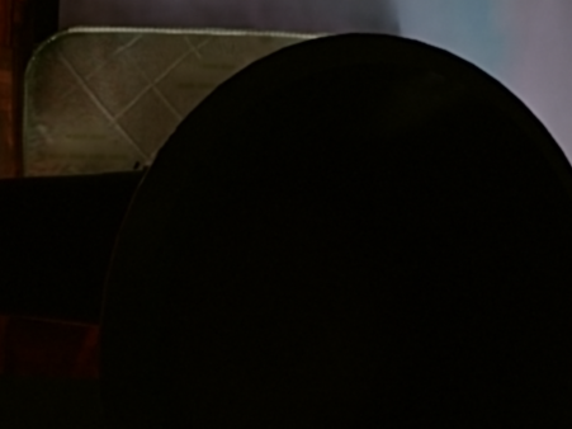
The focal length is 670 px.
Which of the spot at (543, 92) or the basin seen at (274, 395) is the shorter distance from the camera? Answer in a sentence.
The basin seen at (274, 395) sits closer.
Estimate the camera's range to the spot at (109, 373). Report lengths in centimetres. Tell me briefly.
About 22 centimeters from the camera.
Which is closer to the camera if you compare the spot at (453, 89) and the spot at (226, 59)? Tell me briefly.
Looks like the spot at (453, 89).
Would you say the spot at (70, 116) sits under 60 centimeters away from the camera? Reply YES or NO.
NO
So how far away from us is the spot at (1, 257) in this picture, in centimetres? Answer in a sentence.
The depth is 98 centimeters.
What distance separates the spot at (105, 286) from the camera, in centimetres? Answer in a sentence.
I'd estimate 22 centimeters.
